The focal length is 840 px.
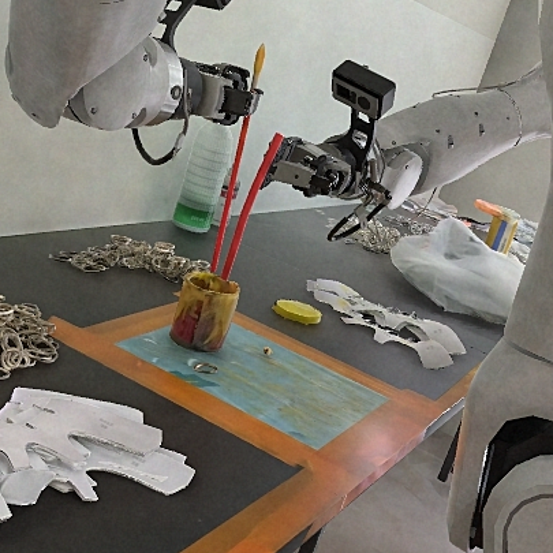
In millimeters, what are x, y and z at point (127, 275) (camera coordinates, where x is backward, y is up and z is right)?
(-1116, 2, -199)

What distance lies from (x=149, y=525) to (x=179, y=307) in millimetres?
366

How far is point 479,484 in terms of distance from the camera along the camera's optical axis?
72.5 centimetres

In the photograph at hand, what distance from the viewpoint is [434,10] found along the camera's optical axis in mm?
2152

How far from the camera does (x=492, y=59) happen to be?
2.686 metres

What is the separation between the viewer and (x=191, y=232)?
56.02 inches

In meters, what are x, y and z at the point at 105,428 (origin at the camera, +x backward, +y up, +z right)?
(-0.675, -0.124, -0.139)

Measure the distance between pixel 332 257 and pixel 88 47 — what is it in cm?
103.0

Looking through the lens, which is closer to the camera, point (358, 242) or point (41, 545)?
point (41, 545)

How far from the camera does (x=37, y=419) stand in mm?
641

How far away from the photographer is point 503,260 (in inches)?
62.53

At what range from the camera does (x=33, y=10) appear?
55.6 centimetres

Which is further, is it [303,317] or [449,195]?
[449,195]

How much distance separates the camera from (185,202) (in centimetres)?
140.0

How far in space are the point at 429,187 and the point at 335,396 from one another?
1.114 feet

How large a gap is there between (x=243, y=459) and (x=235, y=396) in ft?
0.409

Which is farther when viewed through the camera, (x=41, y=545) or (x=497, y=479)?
(x=497, y=479)
